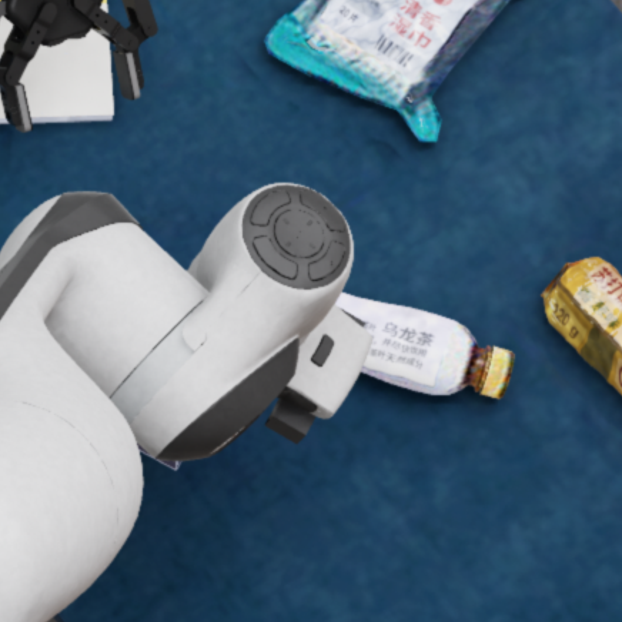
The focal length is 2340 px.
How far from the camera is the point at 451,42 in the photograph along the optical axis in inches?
77.53

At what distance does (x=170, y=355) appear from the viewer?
53.97 inches

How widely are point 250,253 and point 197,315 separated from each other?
0.049 m

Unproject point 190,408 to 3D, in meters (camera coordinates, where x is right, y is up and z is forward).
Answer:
(-0.071, -0.057, 1.371)

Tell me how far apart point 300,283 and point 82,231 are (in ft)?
0.434

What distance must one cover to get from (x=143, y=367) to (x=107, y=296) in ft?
0.154

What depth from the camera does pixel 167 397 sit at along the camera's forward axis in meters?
1.372

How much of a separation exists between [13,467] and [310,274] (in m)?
0.320

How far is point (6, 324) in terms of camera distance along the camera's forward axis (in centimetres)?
123.9

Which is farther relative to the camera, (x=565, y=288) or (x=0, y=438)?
(x=565, y=288)

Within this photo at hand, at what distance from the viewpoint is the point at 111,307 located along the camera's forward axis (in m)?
1.372

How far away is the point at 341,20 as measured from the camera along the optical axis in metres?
1.951

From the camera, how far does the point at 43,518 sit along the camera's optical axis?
1.093 metres

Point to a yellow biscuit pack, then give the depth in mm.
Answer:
(595, 334), 1864 mm

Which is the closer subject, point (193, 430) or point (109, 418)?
point (109, 418)

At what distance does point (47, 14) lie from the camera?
1.750 metres

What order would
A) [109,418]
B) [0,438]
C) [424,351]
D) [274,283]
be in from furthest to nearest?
[424,351] → [274,283] → [109,418] → [0,438]

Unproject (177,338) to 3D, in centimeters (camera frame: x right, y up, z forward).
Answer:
(-7.8, -1.6, 137.4)
